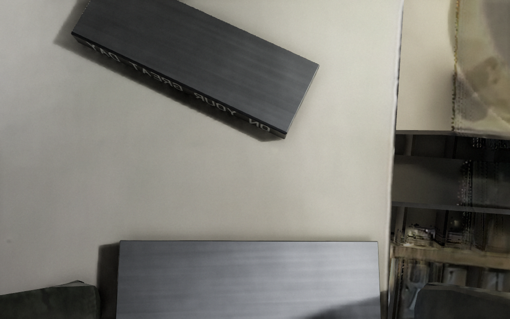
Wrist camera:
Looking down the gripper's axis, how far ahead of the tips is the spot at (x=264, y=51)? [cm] 4.4
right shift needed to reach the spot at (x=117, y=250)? Nope.
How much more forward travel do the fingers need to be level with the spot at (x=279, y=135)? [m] 0.031
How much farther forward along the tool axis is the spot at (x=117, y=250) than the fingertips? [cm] 1.1
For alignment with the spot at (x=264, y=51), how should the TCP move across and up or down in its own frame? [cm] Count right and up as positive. 0.3, 4.7
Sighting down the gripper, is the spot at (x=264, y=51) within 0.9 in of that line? Nope.
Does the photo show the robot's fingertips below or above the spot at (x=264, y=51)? Below.
